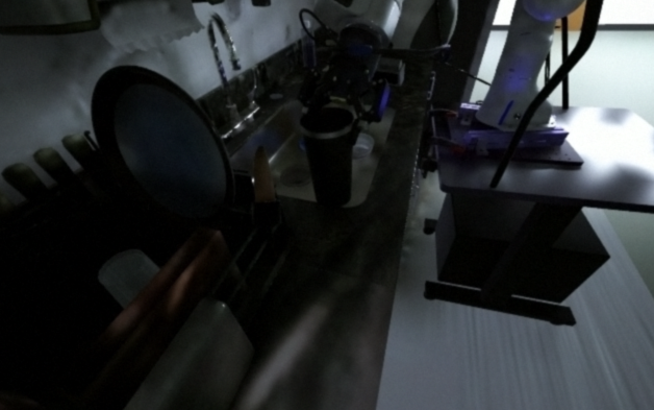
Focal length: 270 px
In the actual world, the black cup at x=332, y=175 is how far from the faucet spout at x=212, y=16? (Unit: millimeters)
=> Around 454 millimetres
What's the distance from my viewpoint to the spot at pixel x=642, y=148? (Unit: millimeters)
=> Around 836 millimetres
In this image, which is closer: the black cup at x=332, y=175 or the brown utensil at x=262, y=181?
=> The brown utensil
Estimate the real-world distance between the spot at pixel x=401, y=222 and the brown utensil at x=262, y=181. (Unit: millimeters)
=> Around 275 millimetres
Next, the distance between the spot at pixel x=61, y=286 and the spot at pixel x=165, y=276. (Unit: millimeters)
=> Around 302 millimetres
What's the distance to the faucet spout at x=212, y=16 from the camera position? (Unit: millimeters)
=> Around 573 millimetres
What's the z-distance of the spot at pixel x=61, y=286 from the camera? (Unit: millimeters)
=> Around 430 millimetres
